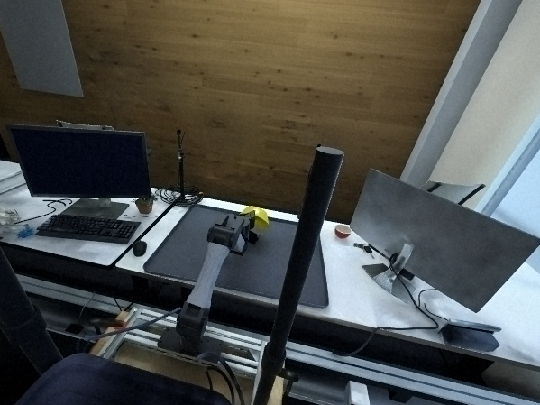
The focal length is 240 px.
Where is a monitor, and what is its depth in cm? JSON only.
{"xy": [462, 244], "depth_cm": 88.6}
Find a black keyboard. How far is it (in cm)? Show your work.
Pixel: (104, 227)
Edge pixels: (41, 224), (134, 233)
Span in pixels = √((134 - 41)² + (233 - 224)²) = 93 px
True span ≈ 45.0 cm
Depth = focal length · true span / span in pixels = 240 · 45.0 / 93 = 116.1 cm
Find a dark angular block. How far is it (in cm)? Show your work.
Pixel: (478, 340)
Edge pixels: (467, 347), (471, 322)
Span in pixels = √((471 - 467)² + (347 - 322)²) = 25 px
True span ≈ 9.6 cm
Depth = focal length · true span / span in pixels = 240 · 9.6 / 25 = 92.2 cm
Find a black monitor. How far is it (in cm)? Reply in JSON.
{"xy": [87, 166], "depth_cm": 119.7}
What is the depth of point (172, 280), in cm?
102.7
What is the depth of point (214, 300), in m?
1.842
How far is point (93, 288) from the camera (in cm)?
182.8
